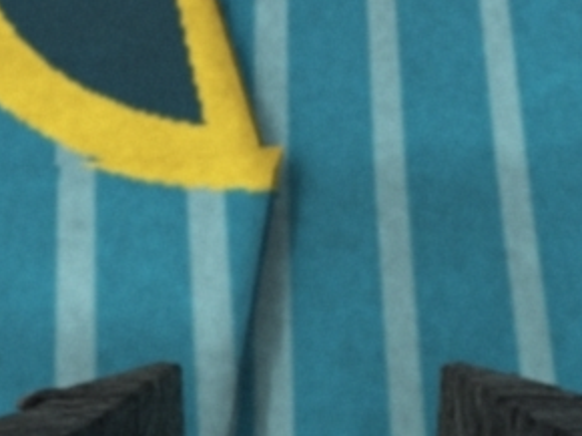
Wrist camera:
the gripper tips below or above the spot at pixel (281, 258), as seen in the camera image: below
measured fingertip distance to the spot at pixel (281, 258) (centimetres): 5.0
